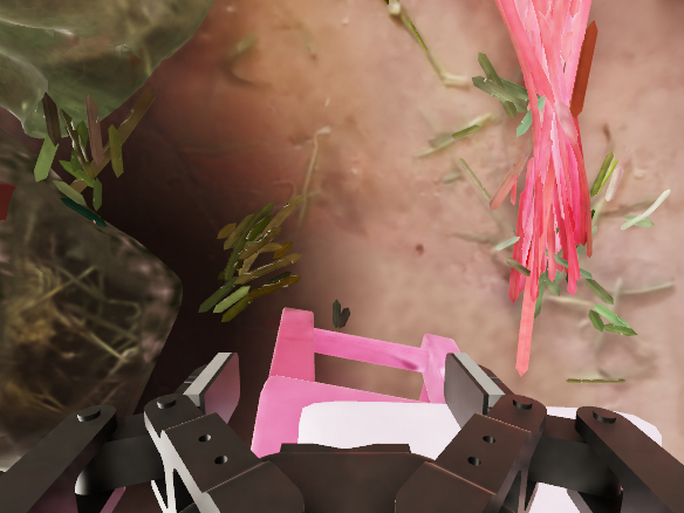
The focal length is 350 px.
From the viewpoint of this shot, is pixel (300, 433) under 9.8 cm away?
No.
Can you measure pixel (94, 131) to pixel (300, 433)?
~35.5 cm.
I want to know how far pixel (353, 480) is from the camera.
~6.9 cm.
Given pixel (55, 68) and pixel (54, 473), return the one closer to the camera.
Pixel (54, 473).
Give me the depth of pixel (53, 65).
~33.7 cm.
